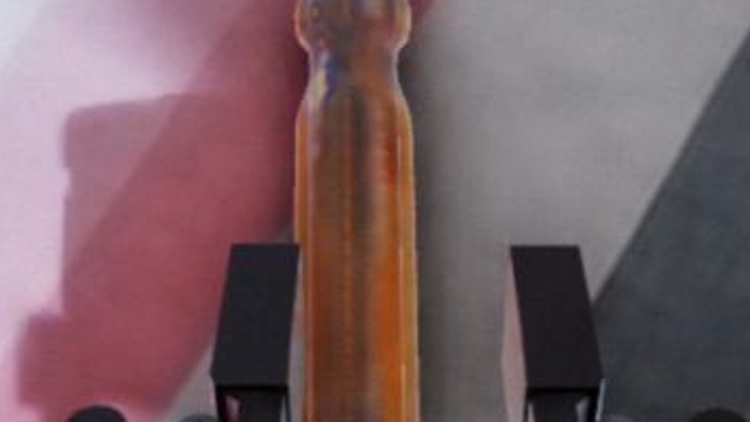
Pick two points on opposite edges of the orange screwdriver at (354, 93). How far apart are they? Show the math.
Physical size ≈ 1.2 cm
Edges: (304, 95), (401, 93)
Size in the image = √((401 − 304)² + (95 − 93)²) = 97 px
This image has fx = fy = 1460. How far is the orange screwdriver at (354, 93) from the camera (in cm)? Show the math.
Depth = focal length × physical size ÷ size in the image = 1460 × 1.2 ÷ 97 = 18.1 cm
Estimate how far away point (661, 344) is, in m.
0.190
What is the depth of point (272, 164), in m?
0.195
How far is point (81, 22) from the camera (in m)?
0.200
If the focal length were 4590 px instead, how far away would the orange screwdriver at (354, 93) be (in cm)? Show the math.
Depth = focal length × physical size ÷ size in the image = 4590 × 1.2 ÷ 97 = 56.8 cm
